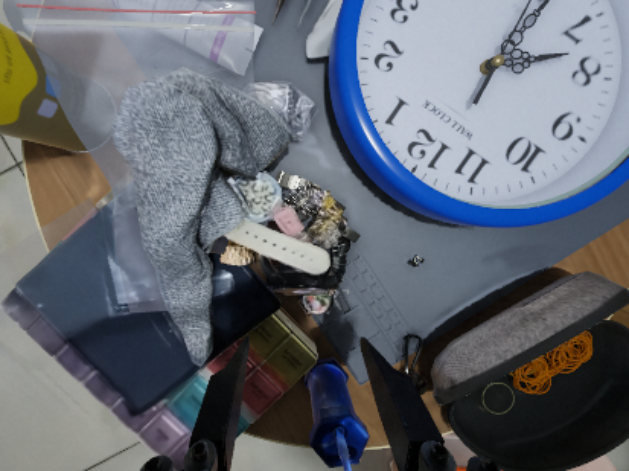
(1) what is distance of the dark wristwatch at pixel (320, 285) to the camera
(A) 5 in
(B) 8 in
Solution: (B) 8 in
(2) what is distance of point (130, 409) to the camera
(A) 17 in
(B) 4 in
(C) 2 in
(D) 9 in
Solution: (D) 9 in
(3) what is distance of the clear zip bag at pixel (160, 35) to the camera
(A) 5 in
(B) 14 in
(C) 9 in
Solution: (A) 5 in
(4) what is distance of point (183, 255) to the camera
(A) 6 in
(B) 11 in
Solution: (A) 6 in
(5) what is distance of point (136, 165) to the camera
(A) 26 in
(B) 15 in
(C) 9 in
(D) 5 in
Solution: (D) 5 in
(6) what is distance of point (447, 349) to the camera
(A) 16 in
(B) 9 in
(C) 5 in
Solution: (B) 9 in
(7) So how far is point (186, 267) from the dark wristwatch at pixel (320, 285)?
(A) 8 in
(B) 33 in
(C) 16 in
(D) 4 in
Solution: (D) 4 in
